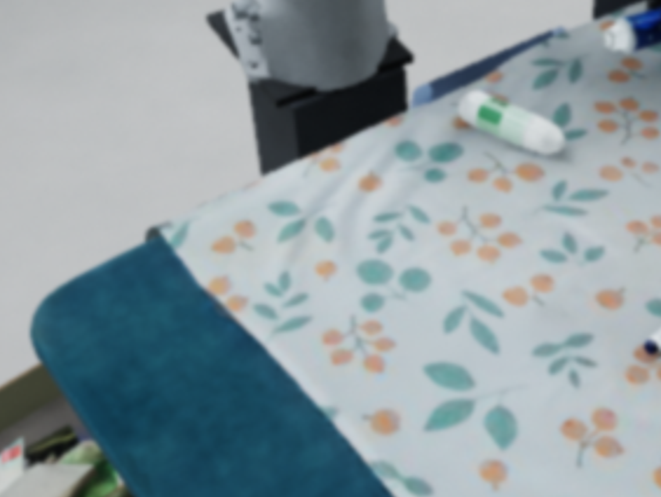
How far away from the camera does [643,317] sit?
1074 mm

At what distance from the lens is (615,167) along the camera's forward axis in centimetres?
123.0

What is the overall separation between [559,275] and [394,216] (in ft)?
0.573

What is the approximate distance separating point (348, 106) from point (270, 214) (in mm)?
224

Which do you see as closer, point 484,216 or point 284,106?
point 484,216

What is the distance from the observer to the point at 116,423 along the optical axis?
1.034m

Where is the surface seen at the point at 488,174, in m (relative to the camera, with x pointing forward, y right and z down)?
(1.236, 0.159, -0.074)

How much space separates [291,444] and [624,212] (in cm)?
41.0

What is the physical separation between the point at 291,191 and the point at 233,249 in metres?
0.099

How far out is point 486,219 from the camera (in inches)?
46.69

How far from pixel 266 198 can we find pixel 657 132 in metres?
0.410

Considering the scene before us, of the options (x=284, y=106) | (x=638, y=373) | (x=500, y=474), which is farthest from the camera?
(x=284, y=106)

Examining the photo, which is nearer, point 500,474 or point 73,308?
point 500,474

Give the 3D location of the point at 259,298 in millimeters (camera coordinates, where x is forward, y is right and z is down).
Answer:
(1127, -65, 46)

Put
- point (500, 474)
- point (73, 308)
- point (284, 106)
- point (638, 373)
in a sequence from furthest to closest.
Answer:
point (284, 106)
point (73, 308)
point (638, 373)
point (500, 474)

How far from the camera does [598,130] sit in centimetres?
127.7

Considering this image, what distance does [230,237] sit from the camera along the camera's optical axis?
1.189 meters

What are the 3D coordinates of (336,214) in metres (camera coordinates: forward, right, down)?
(1.206, 0.006, -0.033)

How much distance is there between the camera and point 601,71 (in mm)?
1355

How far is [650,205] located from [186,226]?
17.76 inches

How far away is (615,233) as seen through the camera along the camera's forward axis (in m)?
1.158

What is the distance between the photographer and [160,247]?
1194 millimetres
